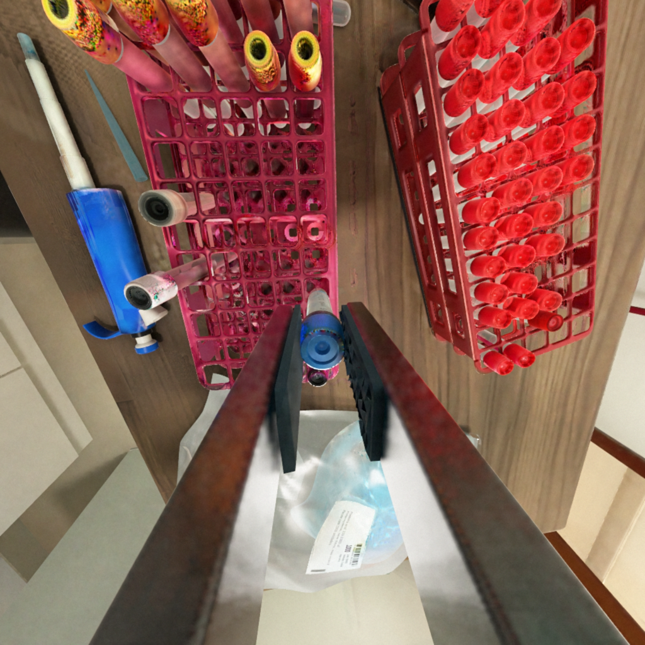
**Question:** Forward distance along the tool axis, fingertips to the red-yellow capped tube at (97,39)?
**Answer:** 1.7 in in the pointing direction.

**Question:** Determine the vertical component, in the gripper camera image, of the red capped tube at (451,58)'s offset from the gripper's pointing line.
**Answer:** 4.6 in up.

**Question:** Is the red capped tube at (451,58) found on the right side of the jaws from the camera's view? Return a boolean.
**Answer:** True

**Question:** tcp to the red capped tube at (451,58) along the approach axis, how far
**Answer:** Approximately 2.8 in.

**Question:** How much higher or lower than the tool line is the red-yellow capped tube at (97,39), as seen by the wrist camera?
**Answer:** It's 4.2 in up.

**Question:** Is the red-yellow capped tube at (97,39) to the gripper's left or to its right?
**Answer:** Looks like left.

